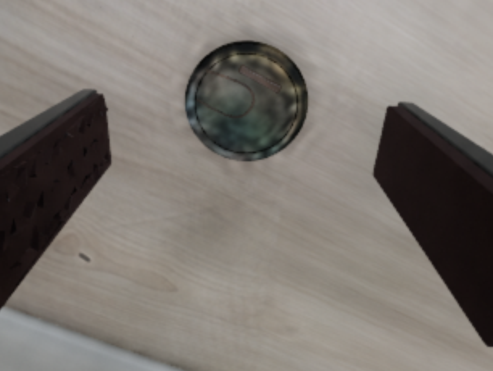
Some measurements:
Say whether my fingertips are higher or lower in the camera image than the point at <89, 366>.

Higher.

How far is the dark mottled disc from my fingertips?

0.054 meters.

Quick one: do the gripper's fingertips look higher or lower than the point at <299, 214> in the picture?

Higher.

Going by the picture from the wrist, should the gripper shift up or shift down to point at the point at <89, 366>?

Down.

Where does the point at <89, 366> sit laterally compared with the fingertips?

0.081 meters to the left.

